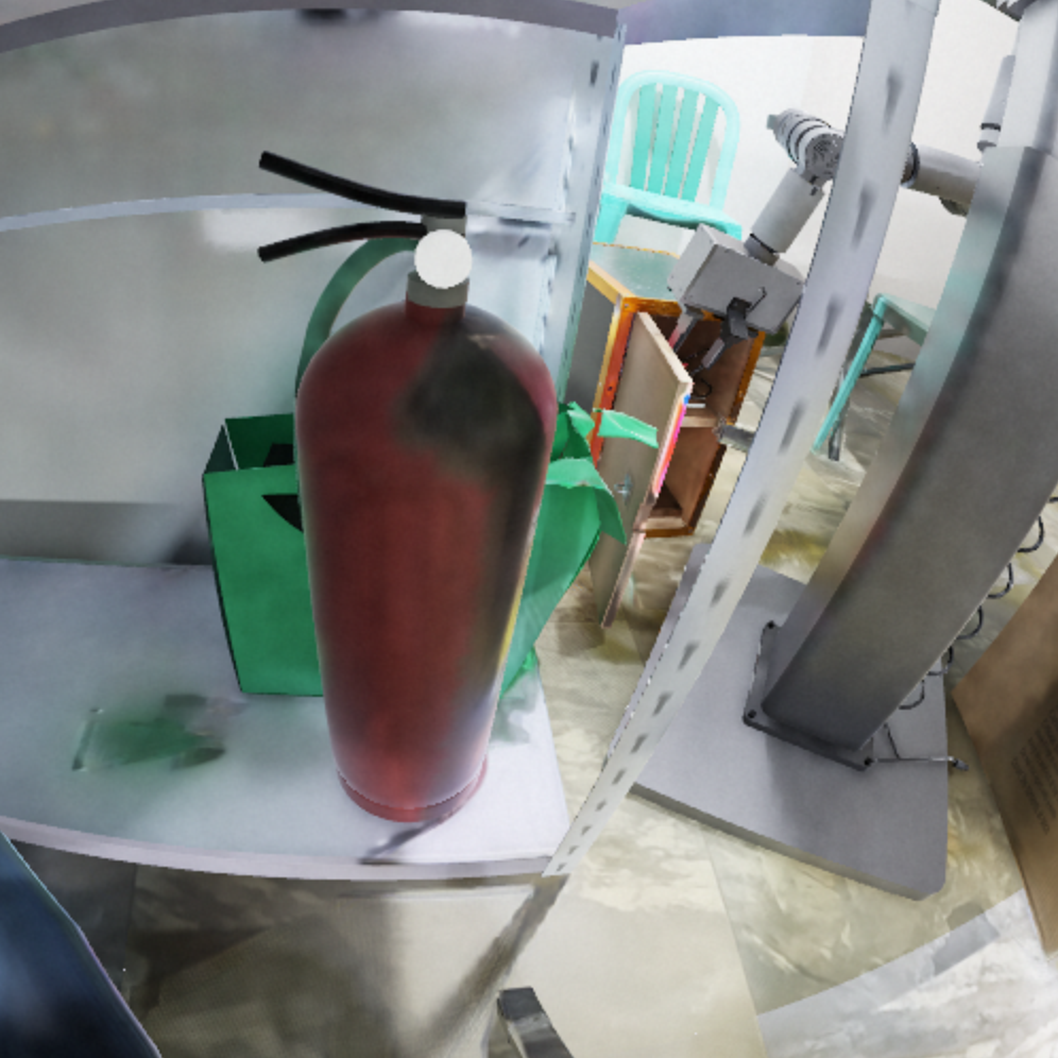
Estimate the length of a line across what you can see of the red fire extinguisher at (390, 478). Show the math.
Actual size ≈ 14.4 cm
Opposite edges: (299, 492), (549, 456)
Size in pixels = √((549 - 299)² + (492 - 456)²) = 253 px
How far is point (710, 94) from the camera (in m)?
1.50
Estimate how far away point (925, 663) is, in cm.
55.6
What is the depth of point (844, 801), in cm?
61.4
